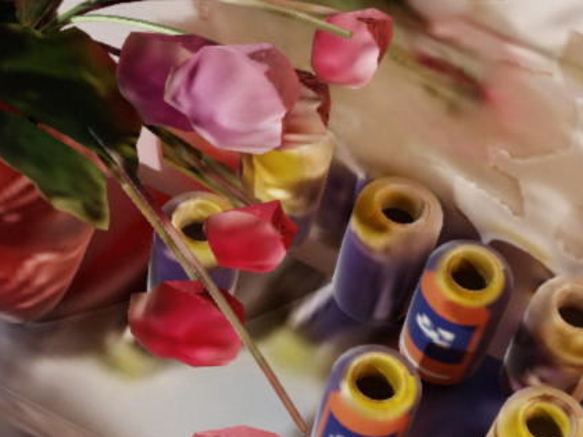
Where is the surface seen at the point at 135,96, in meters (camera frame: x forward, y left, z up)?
(0.529, 0.043, 0.034)

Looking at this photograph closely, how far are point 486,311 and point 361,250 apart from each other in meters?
0.054

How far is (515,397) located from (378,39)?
0.647 feet

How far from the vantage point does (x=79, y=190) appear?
58.6cm

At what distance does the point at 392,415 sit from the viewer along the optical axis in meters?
0.680

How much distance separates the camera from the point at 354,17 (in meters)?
0.532

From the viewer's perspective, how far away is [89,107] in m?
0.554

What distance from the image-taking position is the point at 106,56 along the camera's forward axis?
0.534 m

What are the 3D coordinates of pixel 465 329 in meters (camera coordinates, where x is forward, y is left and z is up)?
(0.713, -0.065, -0.042)

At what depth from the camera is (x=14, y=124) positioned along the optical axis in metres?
0.575

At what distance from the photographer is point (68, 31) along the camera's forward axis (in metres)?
0.534

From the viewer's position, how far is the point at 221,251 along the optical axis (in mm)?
554

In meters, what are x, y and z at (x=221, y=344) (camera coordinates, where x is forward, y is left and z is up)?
(0.555, 0.021, -0.037)

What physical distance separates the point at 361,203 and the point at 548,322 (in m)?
0.084

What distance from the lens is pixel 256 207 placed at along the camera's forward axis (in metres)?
0.556
